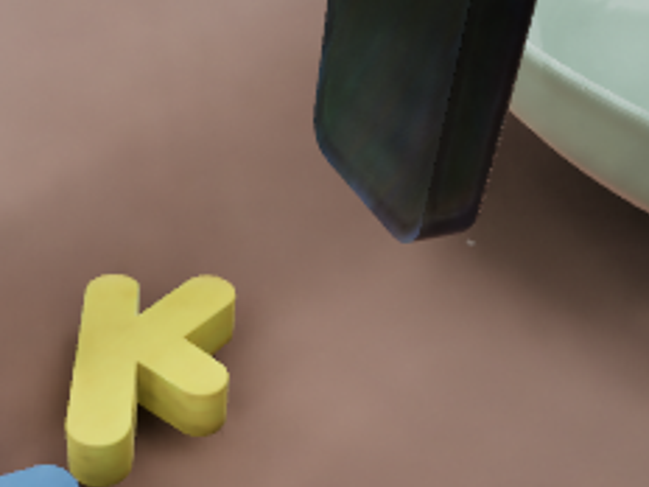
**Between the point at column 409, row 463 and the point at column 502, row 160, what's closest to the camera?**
the point at column 409, row 463

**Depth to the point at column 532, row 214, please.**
18.8cm

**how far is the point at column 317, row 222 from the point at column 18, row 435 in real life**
6.7cm

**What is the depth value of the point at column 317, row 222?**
18.0cm

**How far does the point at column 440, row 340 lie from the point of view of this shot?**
15.9cm

